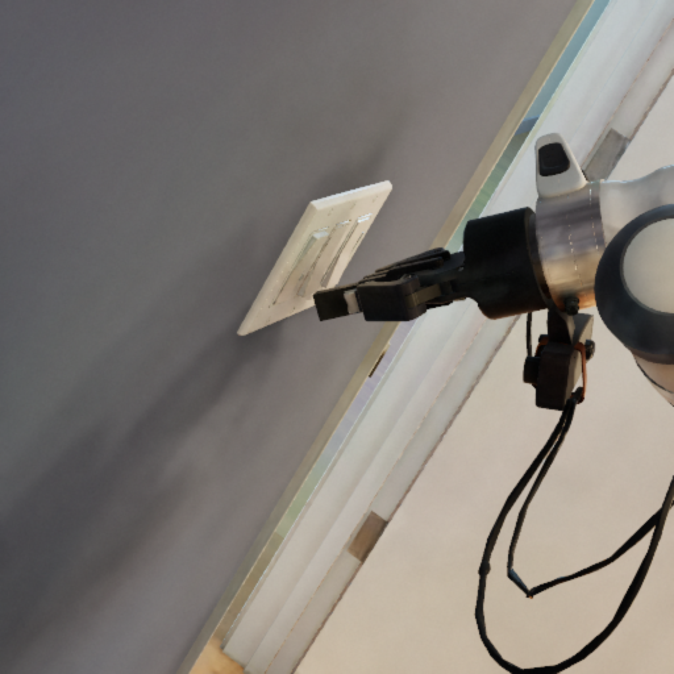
> Now determine: pixel column 670, row 88 or the light switch rocker seen at column 360, row 228, which is farther from the camera?
pixel column 670, row 88
> How far off is pixel column 615, row 660 from whoever took this picture? I need it in feet.
roughly 8.0 feet
> How far does the light switch rocker seen at column 360, row 228 sit from pixel column 615, row 660? I need it in feet.
roughly 4.6 feet
> Camera-to-pixel column 417, row 483 range? I need it in feet.
roughly 8.3 feet
> Is pixel column 394, row 545 nearer than 5 feet to the camera or not?
no
> Is pixel column 560, row 299 further away from the camera than pixel column 460, row 479?
no
> Is pixel column 337, row 640 nearer than 6 feet to the camera or not?
no
